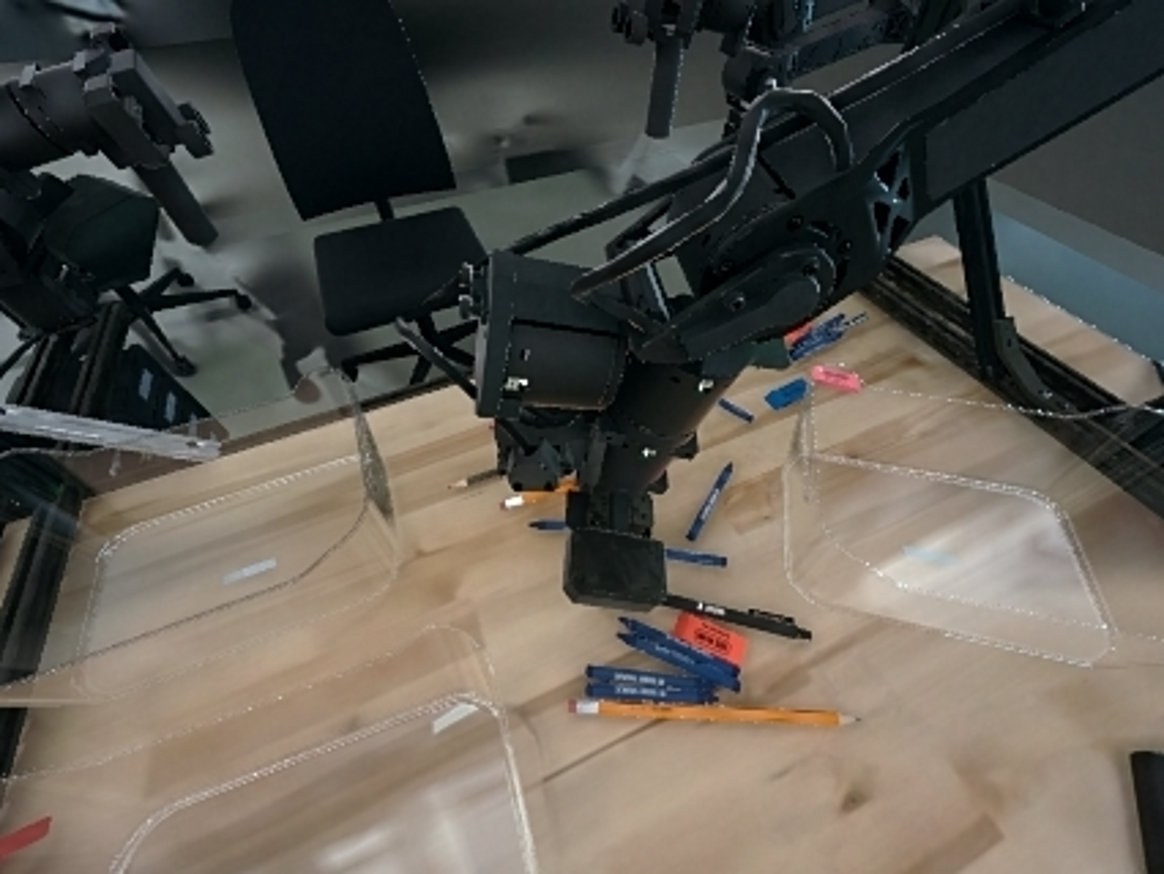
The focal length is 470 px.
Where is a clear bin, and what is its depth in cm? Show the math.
Position in the image: (195, 585)
Opposite edges: (99, 448), (162, 682)
Span in pixels = sqrt((162 - 99)^2 + (682 - 448)^2) = 242 px
Actual span ≈ 17.9 cm
Depth = focal length * actual span / span in pixels = 470 * 17.9 / 242 = 34.8 cm
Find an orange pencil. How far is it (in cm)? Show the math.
Position in the image: (826, 719)
Opposite edges: (568, 706), (860, 719)
Span in pixels = sqrt((860 - 568)^2 + (719 - 706)^2) = 292 px
Actual span ≈ 18.7 cm
Depth = focal length * actual span / span in pixels = 470 * 18.7 / 292 = 30.1 cm
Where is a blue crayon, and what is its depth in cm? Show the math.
Position in the image: (717, 678)
Opposite edges: (615, 633), (740, 687)
Span in pixels = sqrt((740 - 615)^2 + (687 - 633)^2) = 136 px
Actual span ≈ 8.9 cm
Depth = focal length * actual span / span in pixels = 470 * 8.9 / 136 = 30.8 cm
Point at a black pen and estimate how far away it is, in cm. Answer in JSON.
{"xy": [766, 626], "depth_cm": 33.2}
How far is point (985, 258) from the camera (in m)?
0.443
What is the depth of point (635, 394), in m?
0.234
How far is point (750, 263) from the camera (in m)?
0.164
